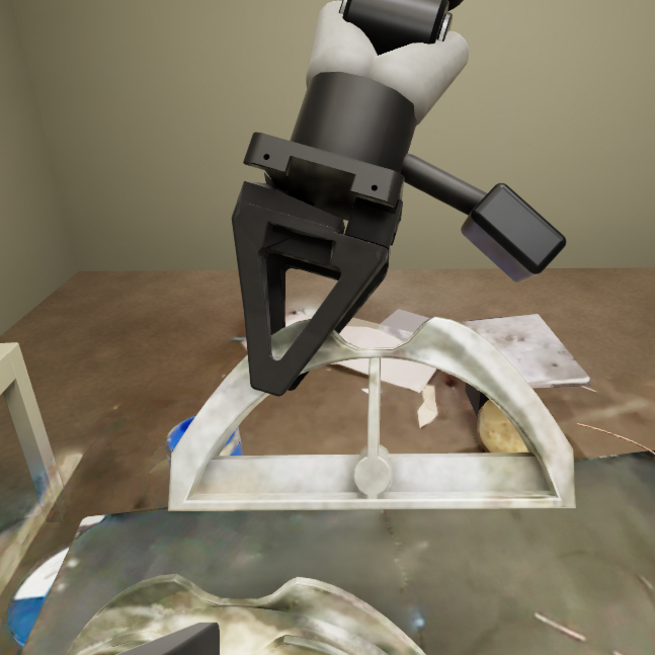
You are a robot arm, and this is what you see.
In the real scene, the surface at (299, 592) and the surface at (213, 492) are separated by 5.9 cm, point to point.
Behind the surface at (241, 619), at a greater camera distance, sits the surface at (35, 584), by 72.1 cm.
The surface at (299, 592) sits 27.5 cm from the camera.
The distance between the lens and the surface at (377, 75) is 25.6 cm.
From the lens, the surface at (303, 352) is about 25.3 cm away.
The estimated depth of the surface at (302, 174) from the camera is 25.1 cm.
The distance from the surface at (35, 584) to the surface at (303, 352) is 94.2 cm.
